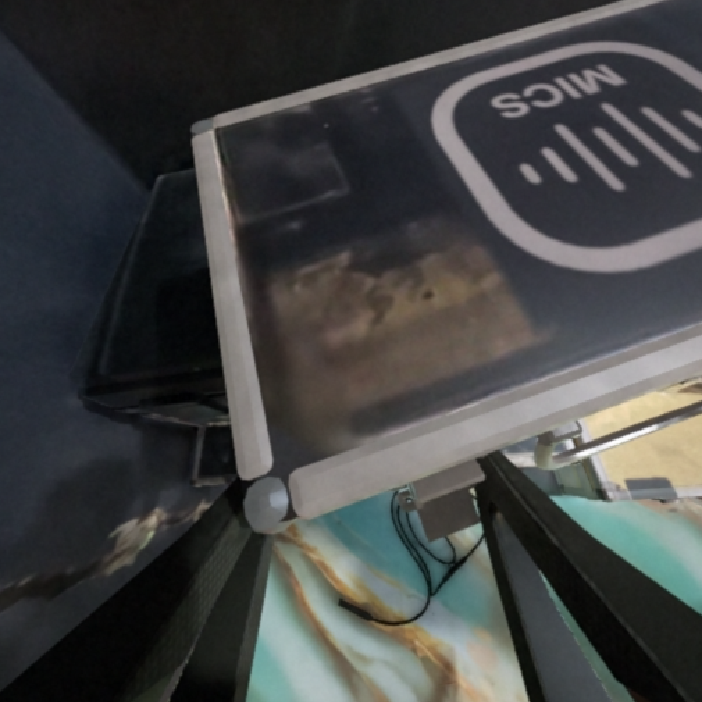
- From this vantage point, how far off is the black cable @ [431, 594] (metres)?
- 0.395 m
- At what distance from the camera does the silver framed black case @ [481, 292] appear (metres)?
- 0.073 m
- If you measured straight from the black cable @ [431, 594] to the silver framed black case @ [481, 292] with a ruler, what would you get (metres)?
- 0.457 m
- depth from camera for pixel [580, 164]
Answer in metres.
- 0.085 m
